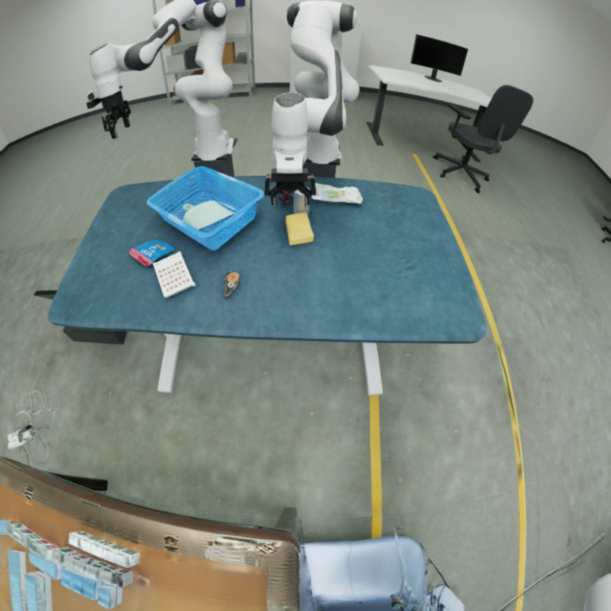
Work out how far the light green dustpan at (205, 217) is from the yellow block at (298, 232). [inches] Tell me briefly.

About 12.8 in apart.

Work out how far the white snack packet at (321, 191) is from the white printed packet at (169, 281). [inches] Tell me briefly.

About 23.7 in apart.

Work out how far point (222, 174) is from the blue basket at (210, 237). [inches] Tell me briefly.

About 12.4 in apart.

